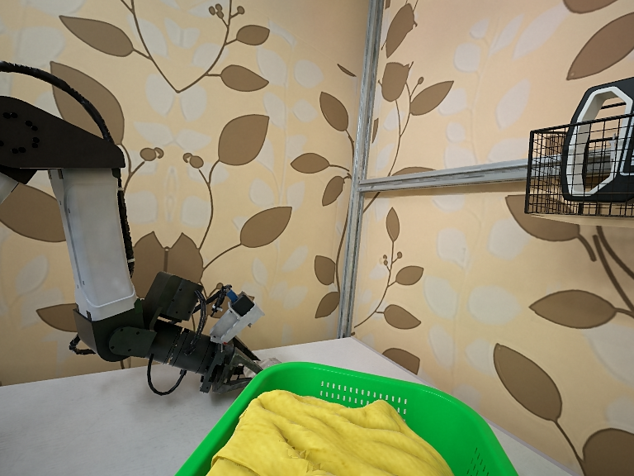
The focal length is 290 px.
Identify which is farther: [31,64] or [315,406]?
[31,64]

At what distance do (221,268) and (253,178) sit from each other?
0.732 feet

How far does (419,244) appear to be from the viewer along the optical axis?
0.658 m

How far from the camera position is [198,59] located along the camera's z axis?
1.981 feet

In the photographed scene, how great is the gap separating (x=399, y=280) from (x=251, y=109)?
527mm

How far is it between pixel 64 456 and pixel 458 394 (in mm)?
607

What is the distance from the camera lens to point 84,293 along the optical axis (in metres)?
0.340

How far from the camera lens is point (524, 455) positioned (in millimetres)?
416

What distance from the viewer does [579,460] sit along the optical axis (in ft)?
1.361

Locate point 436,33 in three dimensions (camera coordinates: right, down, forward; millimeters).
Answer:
(258, -444, 651)

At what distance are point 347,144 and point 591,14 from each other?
1.616 ft

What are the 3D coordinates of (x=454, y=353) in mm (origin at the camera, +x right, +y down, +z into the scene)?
(263, 222, 576)

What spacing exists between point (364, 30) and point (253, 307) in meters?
0.796

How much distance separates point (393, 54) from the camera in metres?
0.760

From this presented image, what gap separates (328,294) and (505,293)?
43.5cm

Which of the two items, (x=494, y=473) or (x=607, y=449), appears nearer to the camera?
(x=494, y=473)

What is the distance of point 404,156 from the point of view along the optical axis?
2.331 feet

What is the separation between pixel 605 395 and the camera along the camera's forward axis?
0.397 meters

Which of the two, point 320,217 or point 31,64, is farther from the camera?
point 320,217

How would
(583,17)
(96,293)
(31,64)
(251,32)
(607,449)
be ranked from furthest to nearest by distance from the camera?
1. (251,32)
2. (31,64)
3. (583,17)
4. (607,449)
5. (96,293)

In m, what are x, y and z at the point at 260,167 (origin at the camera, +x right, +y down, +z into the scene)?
(-0.136, -0.168, 0.693)

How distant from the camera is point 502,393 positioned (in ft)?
1.644

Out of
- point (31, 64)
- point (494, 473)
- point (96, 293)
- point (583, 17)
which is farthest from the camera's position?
point (31, 64)
